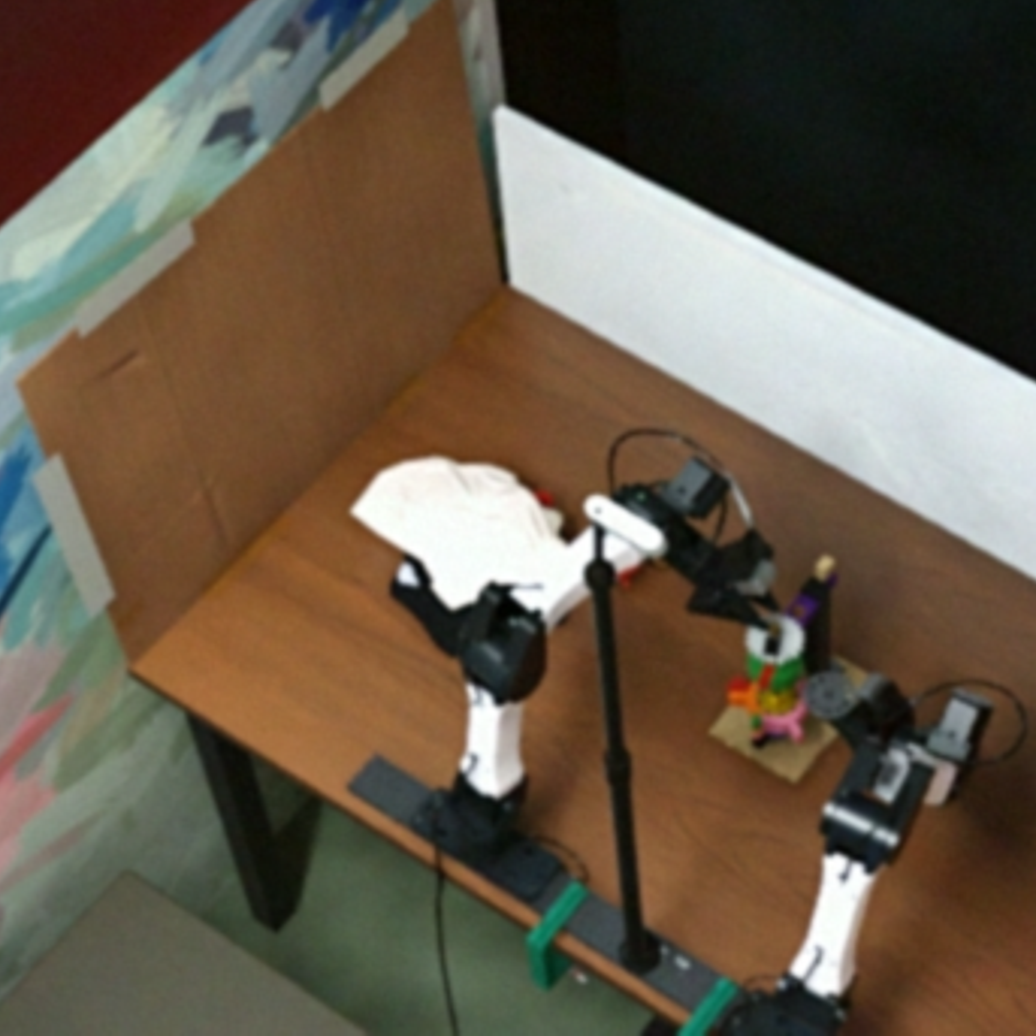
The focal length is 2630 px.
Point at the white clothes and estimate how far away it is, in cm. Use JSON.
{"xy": [442, 521], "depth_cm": 362.9}
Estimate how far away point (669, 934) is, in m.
3.340
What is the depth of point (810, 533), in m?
3.722
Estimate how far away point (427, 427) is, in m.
3.843
